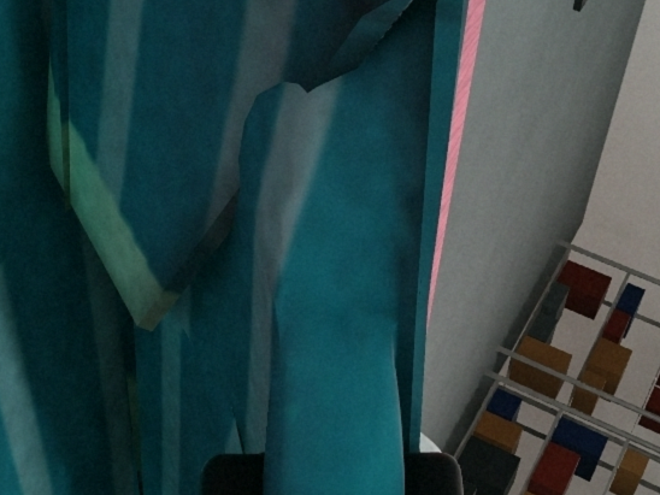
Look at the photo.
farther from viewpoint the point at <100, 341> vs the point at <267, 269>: The point at <100, 341>.
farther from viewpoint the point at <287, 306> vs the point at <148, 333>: The point at <148, 333>.
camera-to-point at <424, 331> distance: 9.9 cm.
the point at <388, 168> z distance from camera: 9.5 cm.
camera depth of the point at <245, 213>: 11.4 cm.
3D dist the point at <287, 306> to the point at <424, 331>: 1.2 cm.
